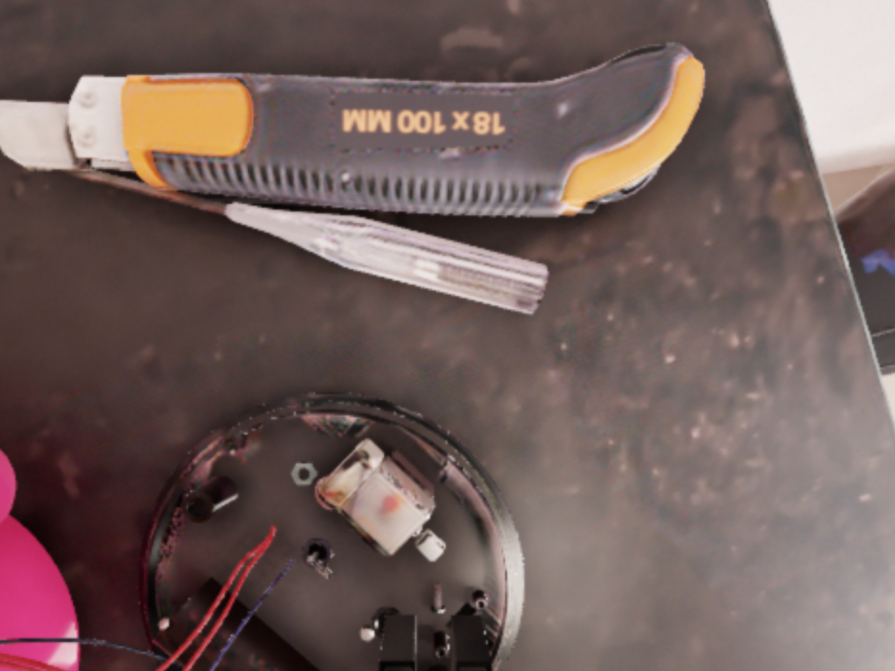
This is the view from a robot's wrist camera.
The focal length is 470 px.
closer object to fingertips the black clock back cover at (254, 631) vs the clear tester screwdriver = The black clock back cover
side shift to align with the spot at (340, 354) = 2.8 centimetres to the left
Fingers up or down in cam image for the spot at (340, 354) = Up
